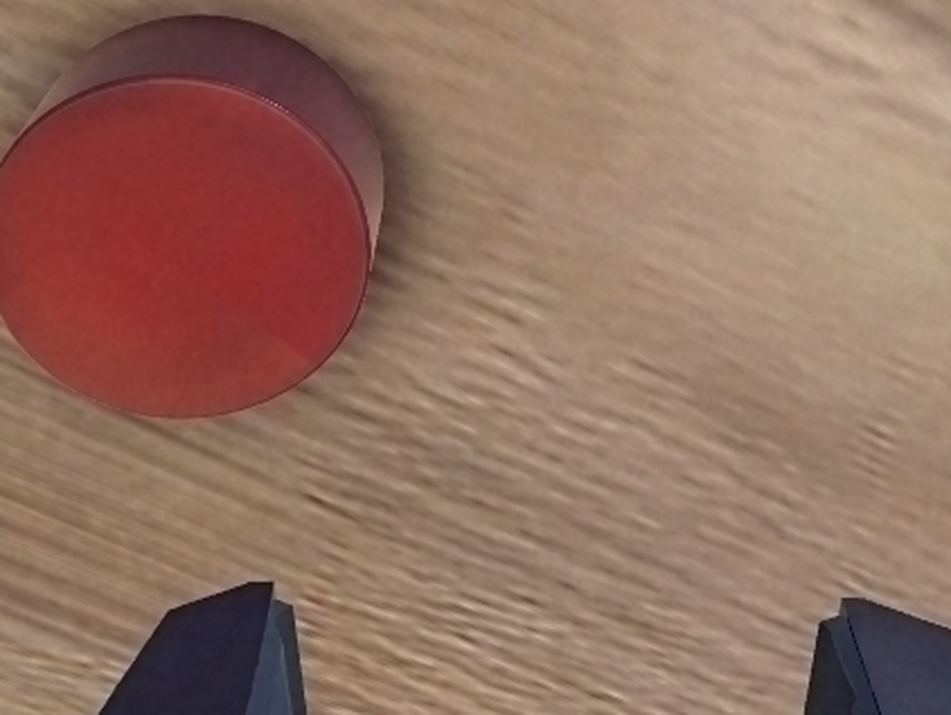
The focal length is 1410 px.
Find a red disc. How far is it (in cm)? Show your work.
Position in the image: (158, 231)
Endpoints: (77, 392), (307, 47)
Apparent size = √((307 - 77)² + (392 - 47)²) = 415 px
Actual size ≈ 4.4 cm
Distance from the camera = focal length · actual size / apparent size = 1410 · 4.4 / 415 = 14.9 cm
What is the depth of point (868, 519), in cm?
18.2
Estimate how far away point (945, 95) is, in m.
0.148
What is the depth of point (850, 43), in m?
0.144
